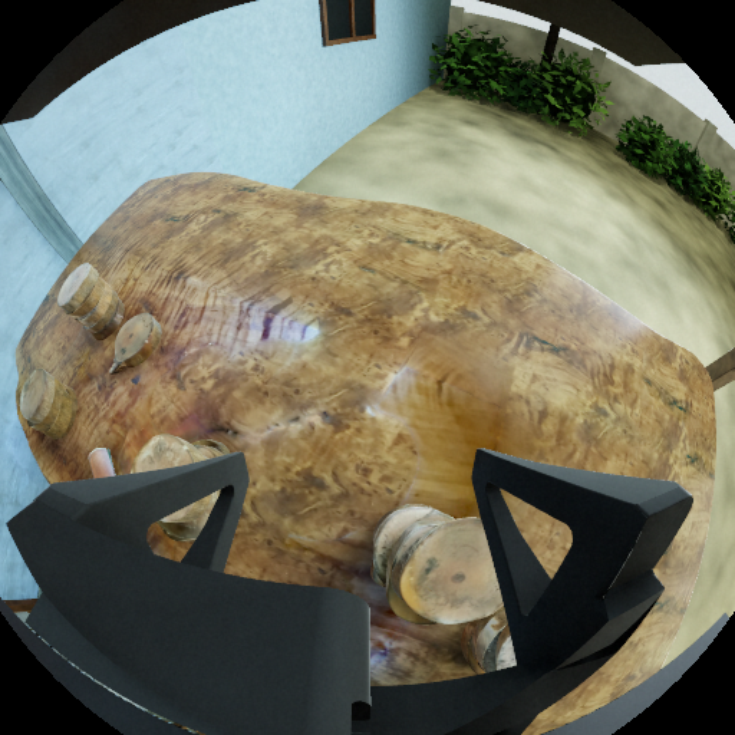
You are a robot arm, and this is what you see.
**Question:** Looking at this photo, is the surface at <626, 478> or the wood slice seen at <39, 388> farther from where the picture was taken?
**Answer:** the wood slice seen at <39, 388>

**Question:** Looking at this photo, is the surface at <322, 398> or the surface at <442, 531> farther from where the picture was taken?
**Answer:** the surface at <322, 398>

**Question:** Looking at this photo, is the surface at <312, 530> or the surface at <296, 204> farther from where the picture was taken?
**Answer:** the surface at <296, 204>

**Question:** Depth reading at the surface at <583, 315>?
**Answer:** 0.340 m

**Question:** Can you tell how far the surface at <259, 340> is from the camera?
**Answer:** 0.328 m

**Question:** Straight-line distance, the wood slice seen at <39, 388> to the surface at <442, 531>?
**Answer:** 0.461 m

**Question:** So how far is the surface at <583, 315> from the surface at <322, 398>?
**Answer:** 0.359 m

